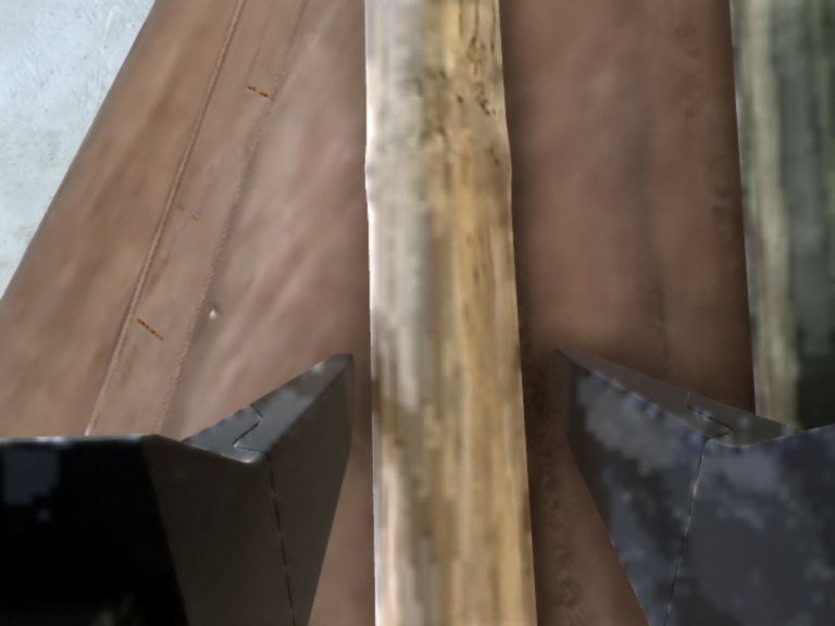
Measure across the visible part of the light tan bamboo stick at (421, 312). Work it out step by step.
Physical size ≈ 3.2 cm
Endpoints: (370, 314), (517, 311)
Size in the image = √((517 − 370)² + (314 − 311)²) = 147 px
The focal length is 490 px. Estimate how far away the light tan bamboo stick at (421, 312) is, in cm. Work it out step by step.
Depth = focal length × physical size / size in the image = 490 × 3.2 / 147 = 10.7 cm
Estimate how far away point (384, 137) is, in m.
0.107
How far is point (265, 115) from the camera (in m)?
0.159
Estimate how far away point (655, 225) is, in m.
0.117
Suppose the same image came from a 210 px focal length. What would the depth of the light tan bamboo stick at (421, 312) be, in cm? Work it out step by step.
Depth = focal length × physical size / size in the image = 210 × 3.2 / 147 = 4.6 cm
